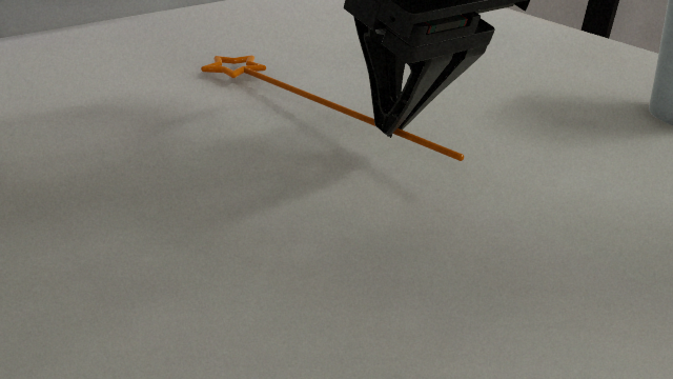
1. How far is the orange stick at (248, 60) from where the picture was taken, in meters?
0.587
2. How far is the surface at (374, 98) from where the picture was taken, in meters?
0.466
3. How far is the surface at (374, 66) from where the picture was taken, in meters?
0.451
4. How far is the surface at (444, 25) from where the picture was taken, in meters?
0.390
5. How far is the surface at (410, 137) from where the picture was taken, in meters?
0.460
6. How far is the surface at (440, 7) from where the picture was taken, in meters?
0.382
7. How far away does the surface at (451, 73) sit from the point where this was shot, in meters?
0.434
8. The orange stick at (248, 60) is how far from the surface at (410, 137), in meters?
0.180
